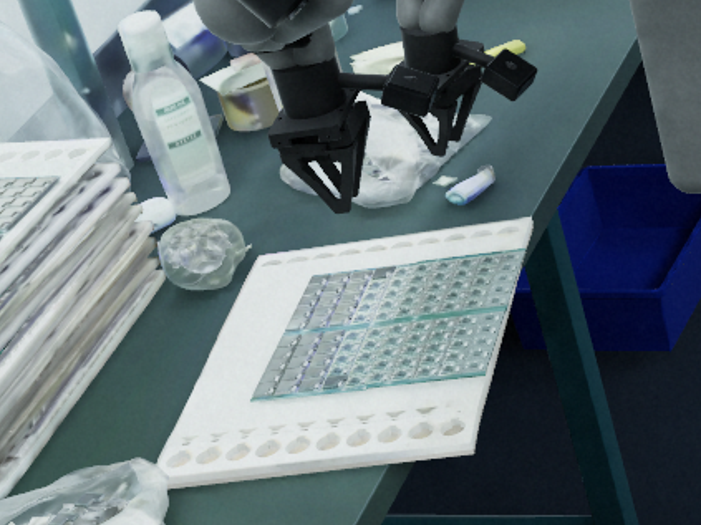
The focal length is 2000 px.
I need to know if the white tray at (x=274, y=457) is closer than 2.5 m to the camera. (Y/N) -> Y
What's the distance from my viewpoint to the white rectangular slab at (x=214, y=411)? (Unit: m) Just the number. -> 1.79
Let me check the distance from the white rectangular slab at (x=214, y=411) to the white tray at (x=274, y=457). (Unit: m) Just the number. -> 0.11
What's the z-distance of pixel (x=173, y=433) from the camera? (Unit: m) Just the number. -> 1.78
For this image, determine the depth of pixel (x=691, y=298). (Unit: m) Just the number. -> 3.16
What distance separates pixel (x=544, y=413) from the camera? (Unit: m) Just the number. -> 3.04
